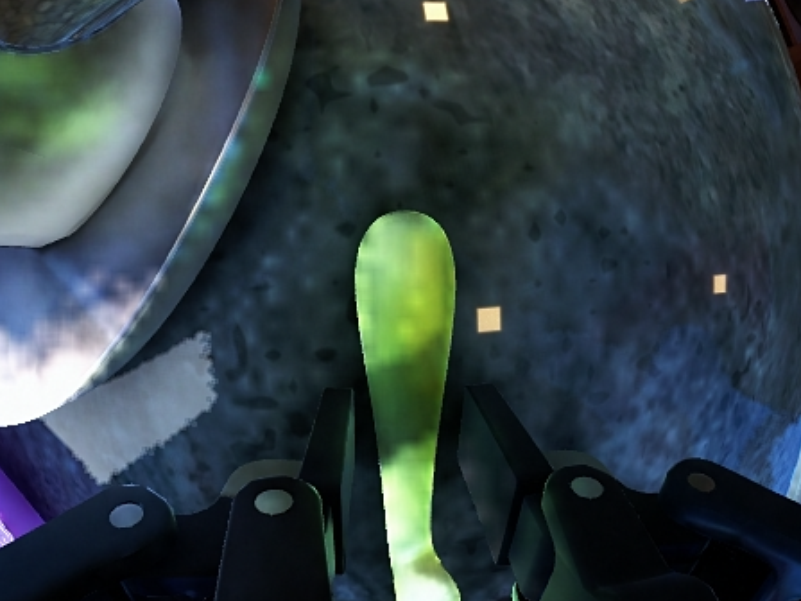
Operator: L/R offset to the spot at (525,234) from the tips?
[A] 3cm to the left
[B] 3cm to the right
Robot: B
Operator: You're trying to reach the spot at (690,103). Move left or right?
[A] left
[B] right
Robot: B
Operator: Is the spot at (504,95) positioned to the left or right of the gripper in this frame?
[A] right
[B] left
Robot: A
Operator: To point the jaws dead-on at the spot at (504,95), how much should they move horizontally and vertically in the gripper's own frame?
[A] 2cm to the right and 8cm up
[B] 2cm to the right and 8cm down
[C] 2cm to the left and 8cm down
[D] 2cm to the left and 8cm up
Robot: A
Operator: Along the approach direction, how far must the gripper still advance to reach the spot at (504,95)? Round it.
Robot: 1cm
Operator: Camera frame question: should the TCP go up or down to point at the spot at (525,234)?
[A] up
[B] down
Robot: A
